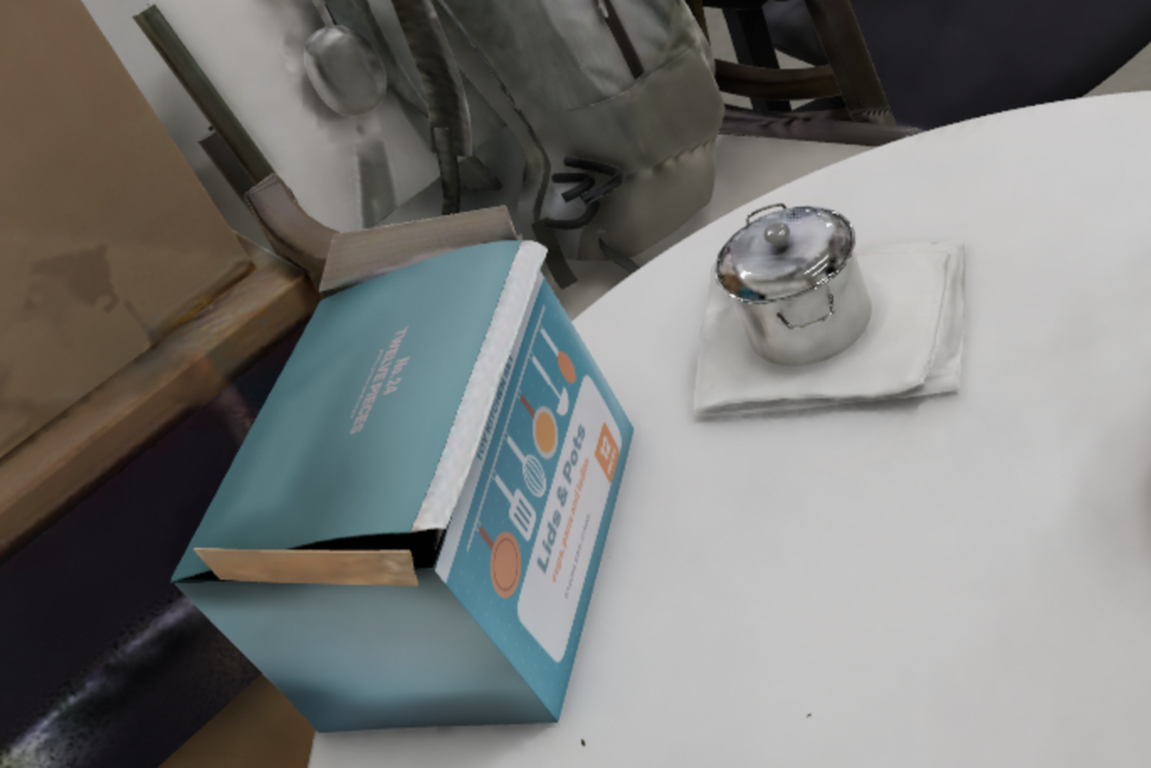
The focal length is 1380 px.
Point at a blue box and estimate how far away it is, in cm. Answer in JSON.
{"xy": [397, 456], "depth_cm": 71.3}
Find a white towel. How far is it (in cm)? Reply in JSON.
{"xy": [911, 365], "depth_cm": 88.6}
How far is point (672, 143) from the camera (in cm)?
140.2
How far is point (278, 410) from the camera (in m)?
0.81
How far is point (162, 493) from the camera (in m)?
1.17
